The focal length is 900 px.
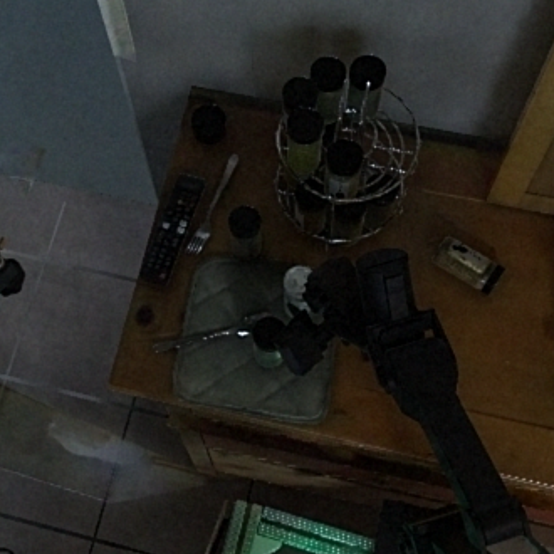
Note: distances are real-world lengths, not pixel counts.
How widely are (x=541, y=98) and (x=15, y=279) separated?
642mm

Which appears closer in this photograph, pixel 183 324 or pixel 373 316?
pixel 373 316

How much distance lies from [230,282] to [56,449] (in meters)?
0.998

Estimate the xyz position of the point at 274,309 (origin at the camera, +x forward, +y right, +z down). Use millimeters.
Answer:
(1246, -4, 46)

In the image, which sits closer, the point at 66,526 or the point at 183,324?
the point at 183,324

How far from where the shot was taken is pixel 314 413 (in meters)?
1.191

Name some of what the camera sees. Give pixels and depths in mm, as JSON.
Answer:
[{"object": "dark lid", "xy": [210, 128], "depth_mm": 1325}, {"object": "black remote control", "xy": [153, 266], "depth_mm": 1252}]

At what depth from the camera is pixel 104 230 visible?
226.1 cm

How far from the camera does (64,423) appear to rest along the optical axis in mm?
2081

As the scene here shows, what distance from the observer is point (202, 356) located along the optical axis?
1220mm

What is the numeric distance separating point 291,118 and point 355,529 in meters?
1.192

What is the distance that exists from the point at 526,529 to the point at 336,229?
520mm

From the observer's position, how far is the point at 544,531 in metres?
1.717

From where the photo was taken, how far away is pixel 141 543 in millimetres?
1986

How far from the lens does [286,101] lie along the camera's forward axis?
1.104m

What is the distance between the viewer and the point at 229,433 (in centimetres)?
144.8

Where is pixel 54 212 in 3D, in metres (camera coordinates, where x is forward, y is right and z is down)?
(2.278, -0.570, -0.165)
